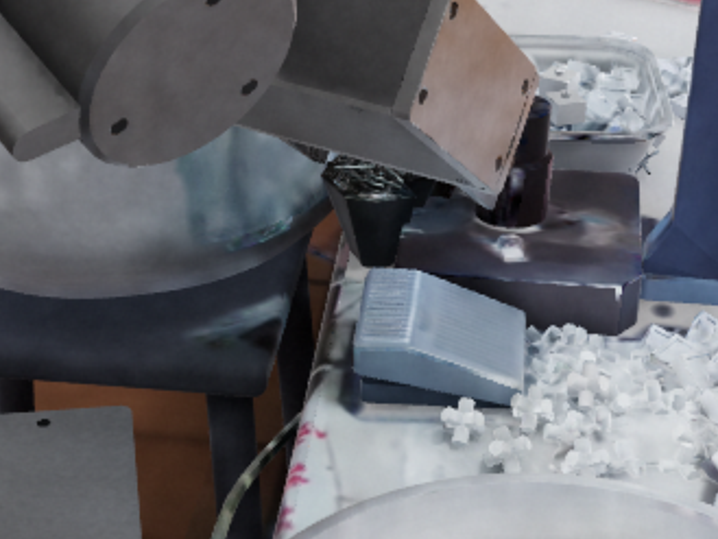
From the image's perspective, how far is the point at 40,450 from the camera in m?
1.188

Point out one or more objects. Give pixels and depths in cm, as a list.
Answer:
- grey foot pedal (407, 361): 80.3 cm

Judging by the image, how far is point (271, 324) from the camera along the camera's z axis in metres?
1.365

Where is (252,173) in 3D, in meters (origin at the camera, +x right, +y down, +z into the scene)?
(-0.075, -0.067, 1.247)

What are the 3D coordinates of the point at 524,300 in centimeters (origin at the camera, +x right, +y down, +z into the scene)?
(8.1, 1.5, 87.0)

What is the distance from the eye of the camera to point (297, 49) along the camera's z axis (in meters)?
0.532

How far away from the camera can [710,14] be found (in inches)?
32.78

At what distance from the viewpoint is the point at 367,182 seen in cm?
90.4

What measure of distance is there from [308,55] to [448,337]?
1.013 ft

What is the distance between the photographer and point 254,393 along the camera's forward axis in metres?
1.319

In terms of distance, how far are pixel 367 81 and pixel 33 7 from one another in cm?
16.2

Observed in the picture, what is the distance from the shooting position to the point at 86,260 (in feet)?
4.112

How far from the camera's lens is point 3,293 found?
1.396 m
